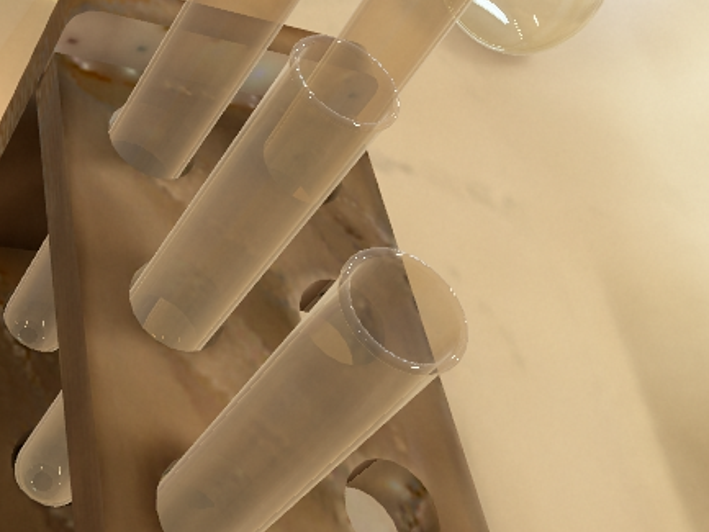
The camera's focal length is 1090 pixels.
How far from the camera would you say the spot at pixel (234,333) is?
14.1cm
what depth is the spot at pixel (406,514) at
14.7cm
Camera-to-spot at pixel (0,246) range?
18.8cm
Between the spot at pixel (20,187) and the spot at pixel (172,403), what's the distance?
6.4cm
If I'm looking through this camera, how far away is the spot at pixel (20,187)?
17.6cm
